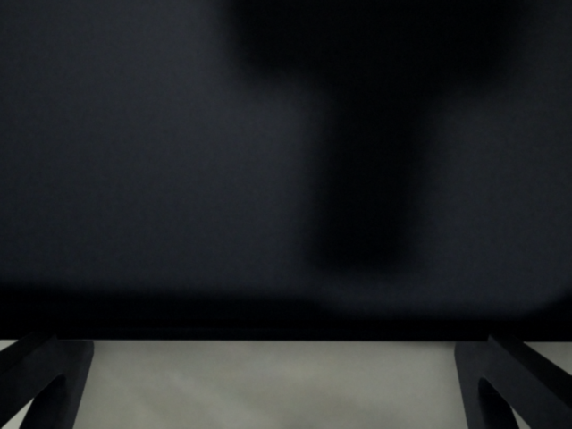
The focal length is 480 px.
Input: Which is more close to camera, the point at 467,19 or the point at 97,371?
Output: point at 467,19
Input: From where this photo was taken, how far away is the point at 192,234, in centimeters?
Output: 8.8
Input: What's the range from the camera to the point at 31,167, in centimeters?
Output: 8.3
Input: Work out how far the point at 204,172 is from the camera's viewpoint. (Unit: centimeters)
Output: 8.3
Input: Give the depth of the point at 338,57 relative to the camera. (Unit: centimeters)
Output: 7.5
Input: Tell me the distance from the viewpoint to the point at 34,323. (Unit: centimeters)
Output: 9.9
